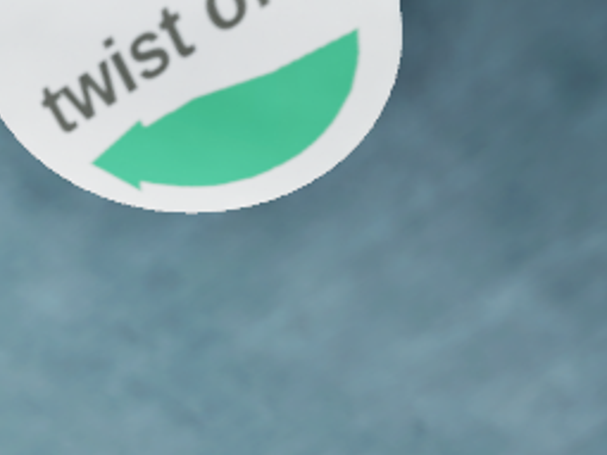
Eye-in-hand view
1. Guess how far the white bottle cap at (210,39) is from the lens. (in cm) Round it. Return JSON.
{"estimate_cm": 10}
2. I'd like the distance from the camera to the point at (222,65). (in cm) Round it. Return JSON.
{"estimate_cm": 10}
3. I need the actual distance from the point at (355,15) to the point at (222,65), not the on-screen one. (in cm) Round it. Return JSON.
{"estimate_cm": 1}
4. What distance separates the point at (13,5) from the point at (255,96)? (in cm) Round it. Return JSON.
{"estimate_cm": 2}
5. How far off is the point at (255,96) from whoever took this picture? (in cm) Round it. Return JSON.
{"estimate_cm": 10}
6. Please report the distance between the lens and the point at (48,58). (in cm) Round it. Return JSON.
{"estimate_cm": 10}
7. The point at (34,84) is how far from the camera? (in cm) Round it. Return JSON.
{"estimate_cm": 10}
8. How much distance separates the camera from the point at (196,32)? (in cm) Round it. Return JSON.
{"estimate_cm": 10}
